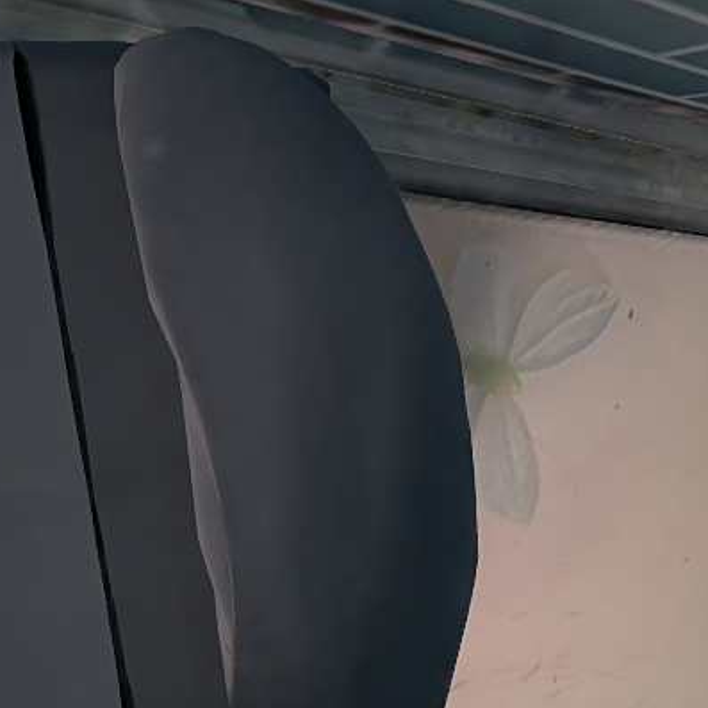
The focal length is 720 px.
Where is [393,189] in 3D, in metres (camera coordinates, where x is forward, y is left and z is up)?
(0.085, -0.005, 0.019)

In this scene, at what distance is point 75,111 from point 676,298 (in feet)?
0.88

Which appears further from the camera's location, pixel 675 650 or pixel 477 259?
pixel 675 650

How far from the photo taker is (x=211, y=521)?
114 mm

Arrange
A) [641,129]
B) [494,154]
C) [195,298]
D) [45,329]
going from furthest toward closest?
1. [641,129]
2. [494,154]
3. [45,329]
4. [195,298]

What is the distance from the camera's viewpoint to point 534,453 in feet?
0.95

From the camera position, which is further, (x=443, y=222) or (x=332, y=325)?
(x=443, y=222)

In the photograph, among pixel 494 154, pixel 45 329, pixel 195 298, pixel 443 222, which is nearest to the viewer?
pixel 195 298

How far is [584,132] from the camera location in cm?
33.2

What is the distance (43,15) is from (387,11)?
0.11 meters

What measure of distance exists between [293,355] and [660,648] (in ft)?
1.19

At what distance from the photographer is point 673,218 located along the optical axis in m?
0.32

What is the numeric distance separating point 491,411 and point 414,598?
7.92 inches

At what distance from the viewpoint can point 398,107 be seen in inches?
11.44

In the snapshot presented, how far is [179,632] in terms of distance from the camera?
0.16 meters

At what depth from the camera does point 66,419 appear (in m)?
0.13

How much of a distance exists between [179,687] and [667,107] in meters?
0.35

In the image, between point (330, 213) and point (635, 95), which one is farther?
point (635, 95)

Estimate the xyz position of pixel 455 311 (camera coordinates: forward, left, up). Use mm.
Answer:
(260, -37, 15)

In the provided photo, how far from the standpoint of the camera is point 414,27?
0.912 feet

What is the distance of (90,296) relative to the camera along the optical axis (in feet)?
0.42

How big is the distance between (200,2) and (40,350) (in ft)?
0.52

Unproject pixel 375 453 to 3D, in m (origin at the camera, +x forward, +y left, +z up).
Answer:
(0.078, -0.002, -0.011)
